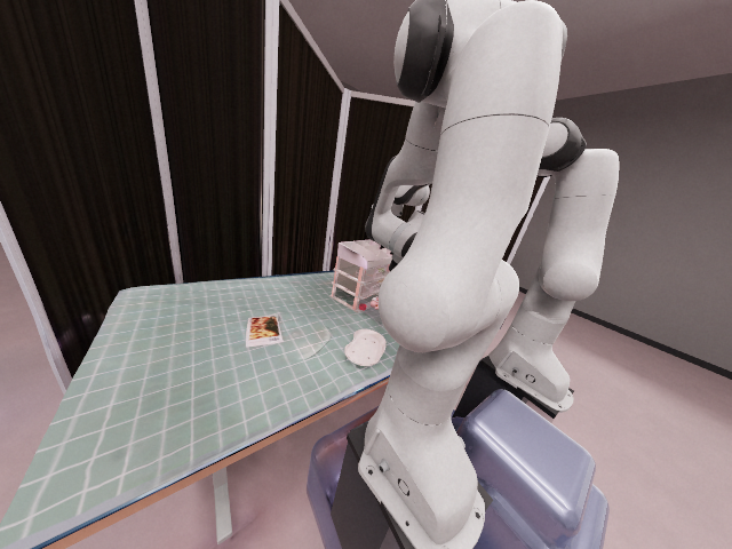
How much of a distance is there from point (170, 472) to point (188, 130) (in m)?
1.136

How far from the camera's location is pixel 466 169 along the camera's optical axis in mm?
221

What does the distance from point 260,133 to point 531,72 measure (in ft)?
3.015

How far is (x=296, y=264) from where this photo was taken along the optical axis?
1319 millimetres

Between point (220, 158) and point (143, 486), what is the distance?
1.021m

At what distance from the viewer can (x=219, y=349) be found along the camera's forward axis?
556 mm

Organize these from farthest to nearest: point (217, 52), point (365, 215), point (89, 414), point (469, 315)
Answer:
point (365, 215)
point (217, 52)
point (89, 414)
point (469, 315)

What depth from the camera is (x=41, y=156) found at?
0.600 metres

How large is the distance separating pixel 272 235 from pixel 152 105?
0.648 m

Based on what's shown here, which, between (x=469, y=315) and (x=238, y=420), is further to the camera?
(x=238, y=420)

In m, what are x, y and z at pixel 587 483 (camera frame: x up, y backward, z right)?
(-0.390, -0.400, 0.413)

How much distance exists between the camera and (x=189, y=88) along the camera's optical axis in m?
0.824

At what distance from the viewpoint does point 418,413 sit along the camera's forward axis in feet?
1.027

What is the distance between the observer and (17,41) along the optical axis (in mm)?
528

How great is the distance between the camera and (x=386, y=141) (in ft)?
4.666

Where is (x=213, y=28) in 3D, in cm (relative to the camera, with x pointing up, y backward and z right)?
(85.6, -74.4, -53.0)

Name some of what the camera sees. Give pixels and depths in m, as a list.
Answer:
- white tray (363, 352): 0.639 m
- picture card (259, 325): 0.667 m
